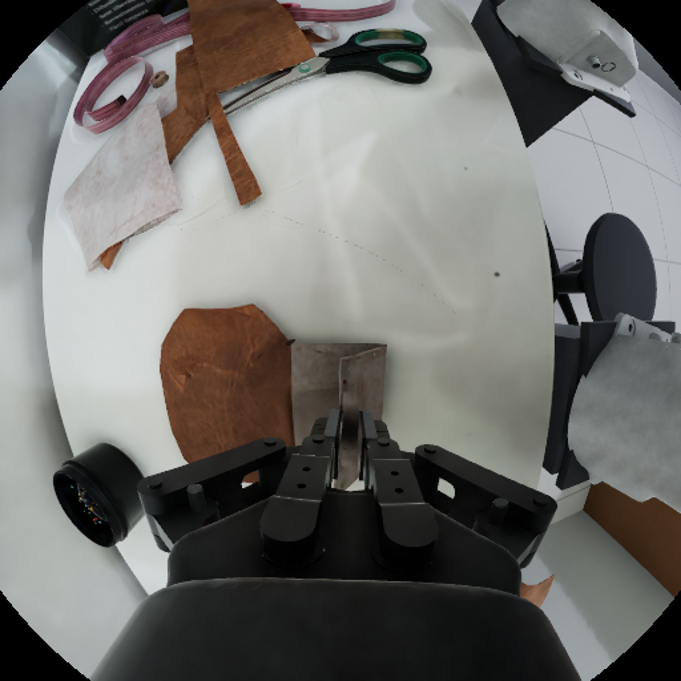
straight-line distance the pink measuring tape at (128, 105) to the pale pink offcut at (132, 200): 12.4 centimetres
viewer distance to the pale pink offcut at (132, 200): 18.0 centimetres
distance from the brown leather scrap at (221, 40) to point (37, 240): 28.8 centimetres
